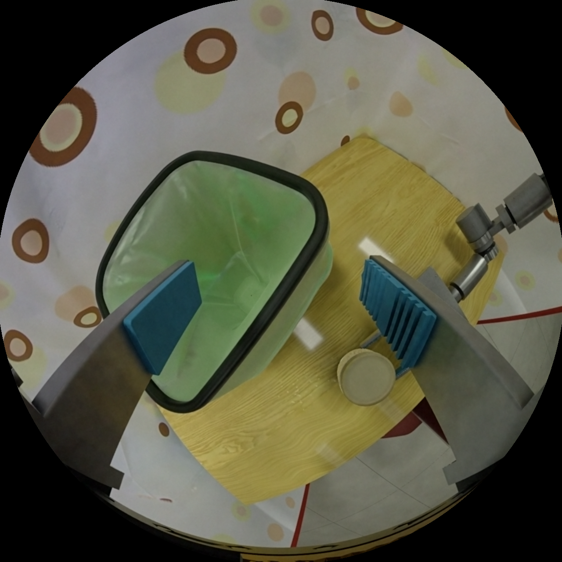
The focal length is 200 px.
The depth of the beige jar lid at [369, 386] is 23 cm.
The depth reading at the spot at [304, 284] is 15 cm.
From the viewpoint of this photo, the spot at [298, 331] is 37 cm away.
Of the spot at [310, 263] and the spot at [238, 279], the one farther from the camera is the spot at [238, 279].
